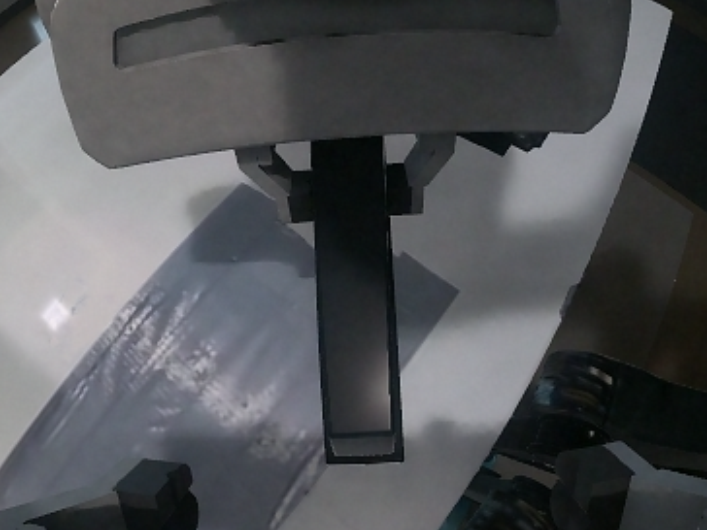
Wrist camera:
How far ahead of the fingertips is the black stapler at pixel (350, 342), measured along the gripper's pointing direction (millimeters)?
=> About 74 millimeters.
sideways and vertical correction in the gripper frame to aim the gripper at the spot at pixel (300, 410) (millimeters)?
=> To center the spot at pixel (300, 410) on the tool axis, the gripper moves 42 millimeters left and 47 millimeters down.
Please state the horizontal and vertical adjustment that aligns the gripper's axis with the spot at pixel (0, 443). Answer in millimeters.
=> To center the spot at pixel (0, 443) on the tool axis, the gripper moves 272 millimeters left and 88 millimeters down.
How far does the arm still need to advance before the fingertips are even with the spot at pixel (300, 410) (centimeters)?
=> Estimated 17 centimeters.
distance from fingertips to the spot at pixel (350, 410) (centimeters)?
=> Estimated at 7 centimeters.
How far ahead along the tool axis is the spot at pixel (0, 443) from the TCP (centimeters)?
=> 14 centimeters forward.
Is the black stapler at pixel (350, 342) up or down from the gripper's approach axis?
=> In gripper coordinates, the vertical direction toward the black stapler at pixel (350, 342) is up.
